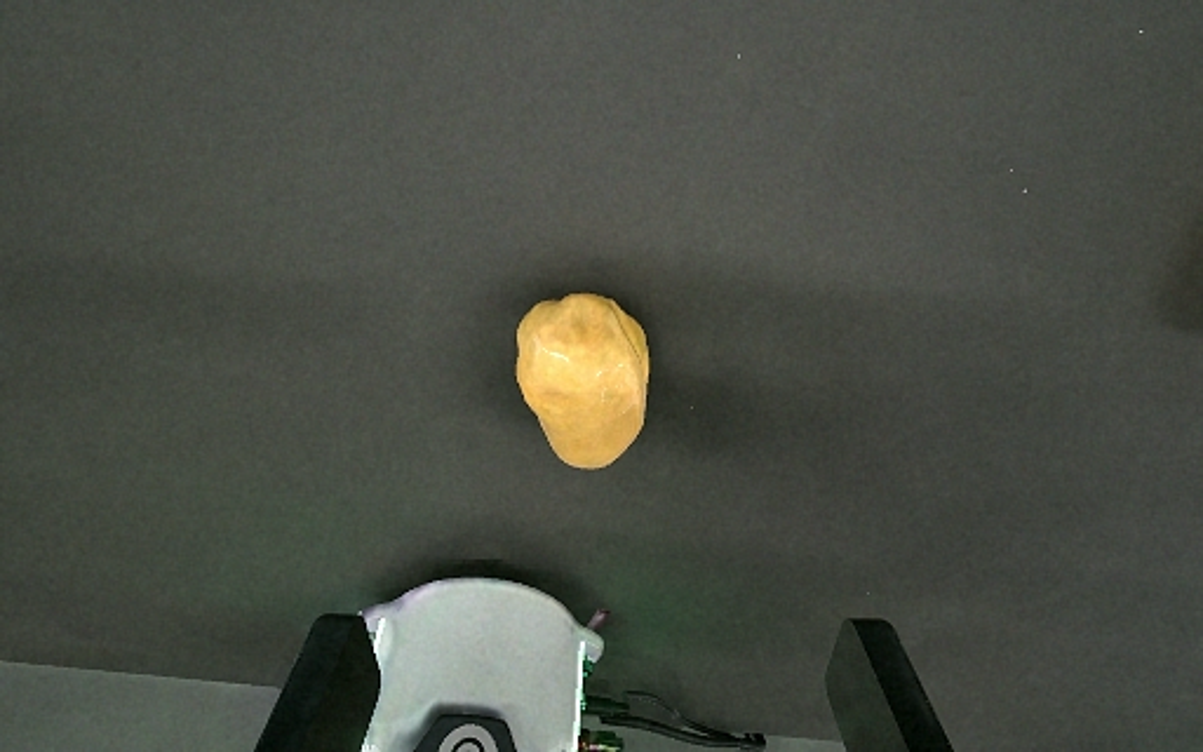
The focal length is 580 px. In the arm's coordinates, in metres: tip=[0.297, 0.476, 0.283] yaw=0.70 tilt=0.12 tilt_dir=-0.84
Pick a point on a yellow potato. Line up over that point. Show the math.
Yellow potato: at (579, 395)
Going straight down, the gripper lands at: (602, 218)
Offset right in the picture: about -0.011 m
Offset up in the picture: about -0.058 m
Picture right, in the arm's axes = (cos(yaw), sin(yaw)) = (cos(0.70), sin(0.70)) = (0.765, 0.644)
Picture up, in the arm's axes = (-sin(yaw), cos(yaw)) = (-0.644, 0.765)
Move = offset right * picture right + offset up * picture up = -0.011 * (0.765, 0.644) + (-0.058) * (-0.644, 0.765) = (0.029, -0.051) m
Target = tip + move = (0.297, 0.476) + (0.029, -0.051) = (0.326, 0.425) m
Distance to move = sqrt(0.029^2 + (-0.051)^2) = 0.059 m
Lined up to begin with (within 0.02 m)? 0.059 >= 0.02, so no
